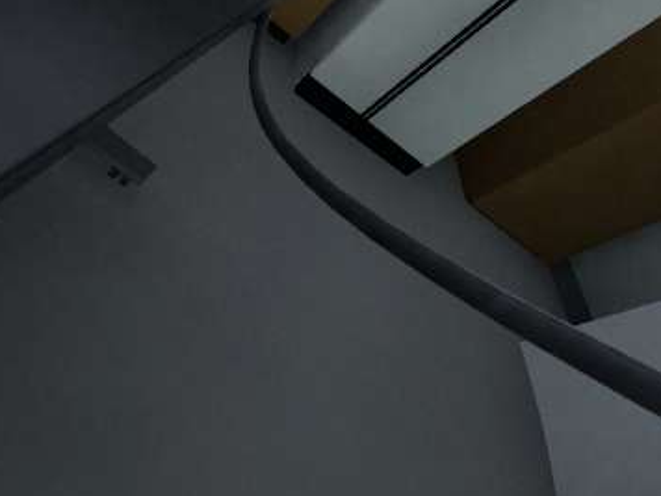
camera range gap point (x=422, y=385) over point (x=182, y=116): 28.1cm
camera range to point (x=374, y=366): 136.2cm
far object point (x=51, y=385) vs point (x=90, y=246): point (x=90, y=246)
distance camera to point (x=30, y=221): 84.5cm
